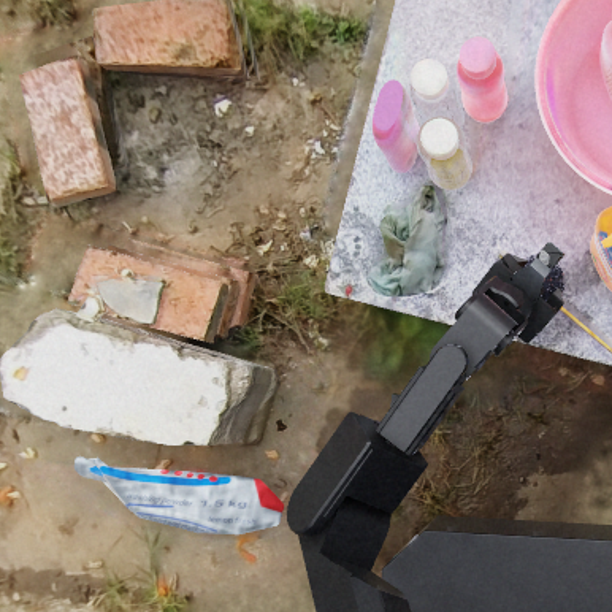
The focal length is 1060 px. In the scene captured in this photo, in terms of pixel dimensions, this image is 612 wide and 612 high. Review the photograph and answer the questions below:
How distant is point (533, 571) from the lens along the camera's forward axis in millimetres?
1516

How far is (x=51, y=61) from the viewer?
6.472 ft

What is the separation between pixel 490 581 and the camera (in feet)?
5.014

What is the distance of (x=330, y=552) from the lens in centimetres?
132.2

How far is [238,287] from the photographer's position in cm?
179.9

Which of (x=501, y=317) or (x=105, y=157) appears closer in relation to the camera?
(x=501, y=317)

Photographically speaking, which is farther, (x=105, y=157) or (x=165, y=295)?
(x=105, y=157)

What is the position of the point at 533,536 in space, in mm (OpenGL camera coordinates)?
(333, -339, -1522)

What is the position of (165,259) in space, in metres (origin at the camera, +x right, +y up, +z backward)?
(-0.240, 0.079, -1.882)

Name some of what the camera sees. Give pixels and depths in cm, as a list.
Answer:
- concrete block (216, 409): 169.2 cm
- plastic bag (246, 514): 172.6 cm
- red brick (81, 151): 189.1 cm
- green cloth rag (411, 227): 153.2 cm

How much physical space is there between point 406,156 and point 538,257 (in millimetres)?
278

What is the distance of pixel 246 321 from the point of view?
1892 millimetres

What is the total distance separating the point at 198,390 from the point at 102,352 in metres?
0.170

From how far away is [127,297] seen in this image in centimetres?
175.1

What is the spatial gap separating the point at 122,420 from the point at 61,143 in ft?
1.668

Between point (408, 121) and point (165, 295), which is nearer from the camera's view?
point (408, 121)

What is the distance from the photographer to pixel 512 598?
1519 mm

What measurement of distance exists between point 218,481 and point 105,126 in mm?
685
